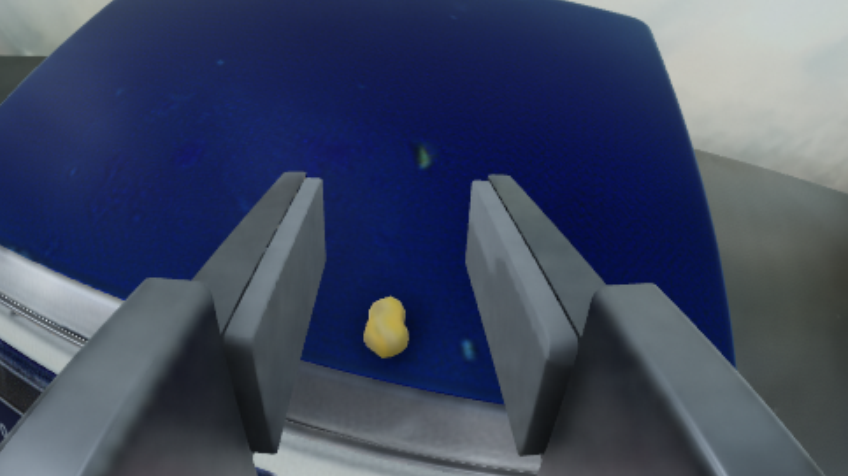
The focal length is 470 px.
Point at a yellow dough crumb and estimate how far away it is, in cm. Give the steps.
Location: (380, 327)
Edge pixels: (380, 300), (388, 356)
Size in pixels = sqrt((388 - 380)**2 + (356 - 300)**2) = 57 px
Real size ~ 1.4 cm
Distance from the camera = focal length * real size / size in pixels = 470 * 1.4 / 57 = 11.5 cm
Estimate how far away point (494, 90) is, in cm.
17.5
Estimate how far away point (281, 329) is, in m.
0.052
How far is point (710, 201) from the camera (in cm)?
29.1
